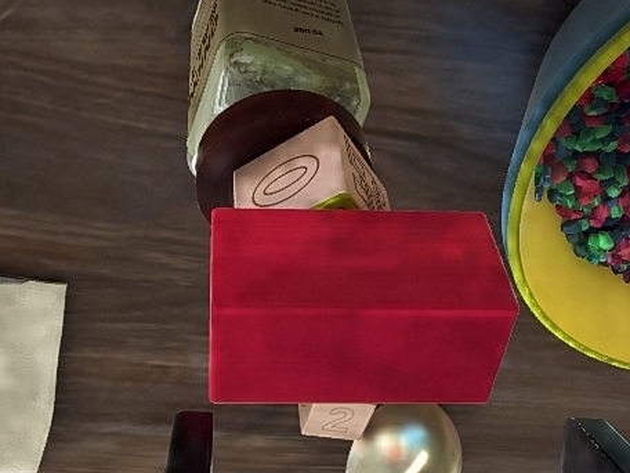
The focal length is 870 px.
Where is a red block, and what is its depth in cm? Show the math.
Location: (395, 293)
Edges: (210, 305), (519, 308)
Apparent size = sqrt((519 - 210)^2 + (308 - 305)^2) = 309 px
Physical size ≈ 5.8 cm
Distance from the camera = focal length * physical size / apparent size = 870 * 5.8 / 309 = 16.3 cm
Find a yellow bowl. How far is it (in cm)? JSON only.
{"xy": [582, 307], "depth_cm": 31.7}
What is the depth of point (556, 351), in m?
0.43
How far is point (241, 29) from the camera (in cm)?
23.2
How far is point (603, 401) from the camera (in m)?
0.45
